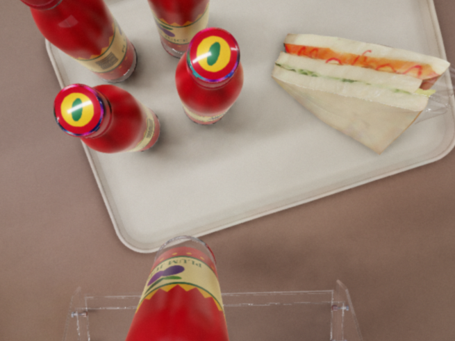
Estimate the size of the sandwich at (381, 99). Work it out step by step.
Physical span ≈ 15.5 cm
Endpoints: (272, 72), (442, 114)
Span in pixels = √((442 - 272)² + (114 - 72)²) = 175 px
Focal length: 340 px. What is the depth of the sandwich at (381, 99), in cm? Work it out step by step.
Distance = focal length × physical span / span in pixels = 340 × 15.5 / 175 = 30.1 cm
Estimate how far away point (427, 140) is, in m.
0.362
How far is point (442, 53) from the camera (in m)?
0.338
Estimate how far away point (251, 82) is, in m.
0.355
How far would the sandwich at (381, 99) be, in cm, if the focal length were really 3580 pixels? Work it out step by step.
Distance = focal length × physical span / span in pixels = 3580 × 15.5 / 175 = 317.1 cm
